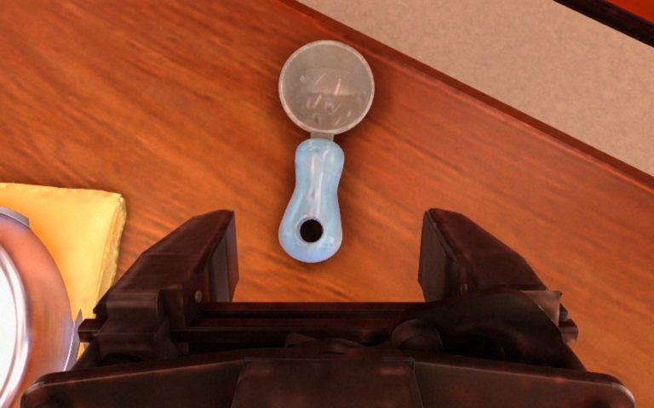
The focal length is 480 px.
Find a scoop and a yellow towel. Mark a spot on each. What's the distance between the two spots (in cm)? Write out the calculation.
Scoop: at (338, 100), depth ≈ 19.6 cm
Yellow towel: at (89, 217), depth ≈ 18.4 cm
Gap across the image ≈ 10.8 cm
Depth gap = 19.6 - 18.4 = 1.2 cm
Straight-line distance = √(gap across the image² + depth gap²) = √(10.8² + 1.2²) = 10.9 cm
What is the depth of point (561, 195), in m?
0.190
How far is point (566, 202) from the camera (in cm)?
19.0
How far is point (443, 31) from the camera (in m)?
0.883
